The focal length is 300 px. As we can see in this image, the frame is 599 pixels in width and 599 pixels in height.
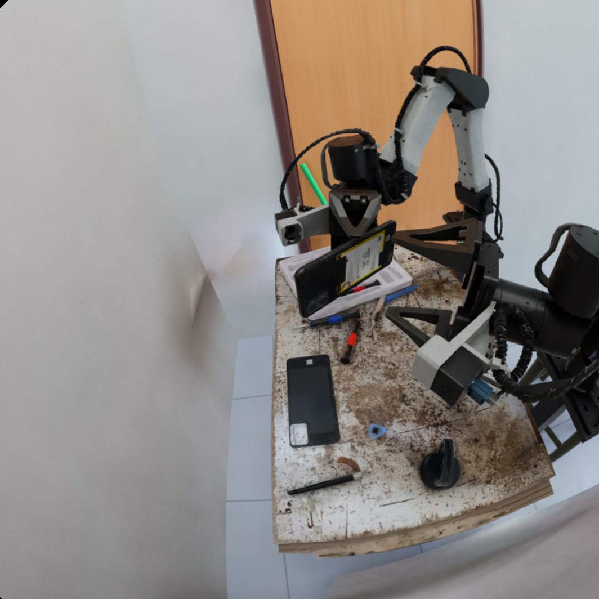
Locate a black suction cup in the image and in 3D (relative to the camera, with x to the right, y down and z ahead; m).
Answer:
(438,463), at (0.173, 0.209, 0.315)

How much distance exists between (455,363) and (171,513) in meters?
0.78

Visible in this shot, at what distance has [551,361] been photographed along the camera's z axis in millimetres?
374

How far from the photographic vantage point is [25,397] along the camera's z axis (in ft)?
1.01

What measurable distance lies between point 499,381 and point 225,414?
112.9 centimetres

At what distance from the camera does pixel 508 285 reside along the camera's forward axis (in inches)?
8.89

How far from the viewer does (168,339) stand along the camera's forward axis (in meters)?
0.81

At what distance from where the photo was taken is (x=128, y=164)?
0.67 metres

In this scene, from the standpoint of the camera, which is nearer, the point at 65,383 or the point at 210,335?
the point at 65,383

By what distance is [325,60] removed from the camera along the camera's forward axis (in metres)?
0.69

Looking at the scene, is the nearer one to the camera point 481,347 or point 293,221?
point 481,347

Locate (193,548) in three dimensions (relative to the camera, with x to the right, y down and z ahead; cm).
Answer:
(-31.7, 69.7, 61.0)

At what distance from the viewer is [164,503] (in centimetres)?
57.9

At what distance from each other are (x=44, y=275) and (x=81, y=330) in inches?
5.26

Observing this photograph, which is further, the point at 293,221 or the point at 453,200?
the point at 453,200

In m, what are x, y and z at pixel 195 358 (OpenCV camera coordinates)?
(-0.358, 0.200, 0.971)

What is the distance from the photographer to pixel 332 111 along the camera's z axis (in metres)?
0.80

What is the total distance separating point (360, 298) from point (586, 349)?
39.3cm

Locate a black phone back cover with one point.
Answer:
(311,389)
